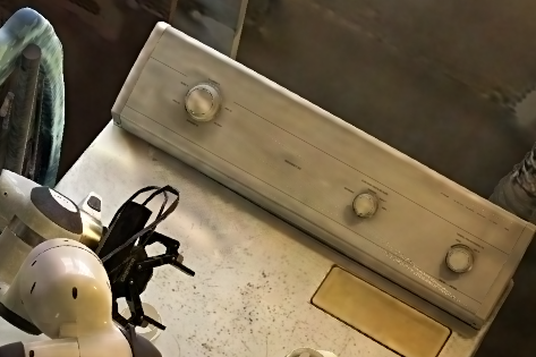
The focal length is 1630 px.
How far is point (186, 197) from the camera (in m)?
2.777
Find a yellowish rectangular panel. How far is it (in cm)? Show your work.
Pixel: (389, 314)
Edges: (322, 283), (439, 350)
Size in pixels = √((439 − 322)² + (350 − 283)²) = 135 px
True size ≈ 22.1 cm
Depth = focal length × true size ÷ size in pixels = 1630 × 22.1 ÷ 135 = 266.8 cm
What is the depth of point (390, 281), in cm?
273.3
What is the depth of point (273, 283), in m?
2.711
